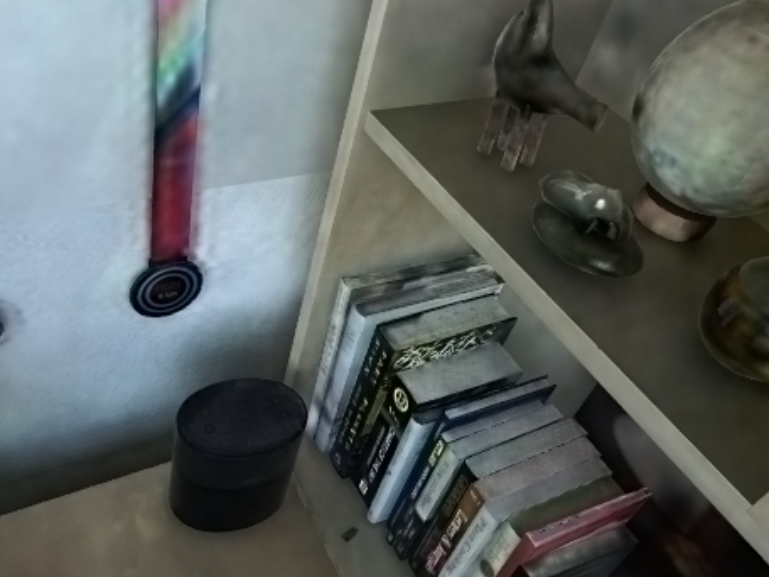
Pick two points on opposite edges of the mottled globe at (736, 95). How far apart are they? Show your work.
Physical size ≈ 13.1 cm
Opposite edges: (736, 2), (736, 215)
Apparent size = 215 − 2 = 213 px
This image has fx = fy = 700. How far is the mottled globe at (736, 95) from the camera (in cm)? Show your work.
Distance from the camera = focal length × physical size ÷ apparent size = 700 × 13.1 ÷ 213 = 43.1 cm
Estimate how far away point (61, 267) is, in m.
0.697
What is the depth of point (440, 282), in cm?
76.0
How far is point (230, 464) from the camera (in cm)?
69.5
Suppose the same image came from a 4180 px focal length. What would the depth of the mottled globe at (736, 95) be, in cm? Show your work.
Distance from the camera = focal length × physical size ÷ apparent size = 4180 × 13.1 ÷ 213 = 257.1 cm
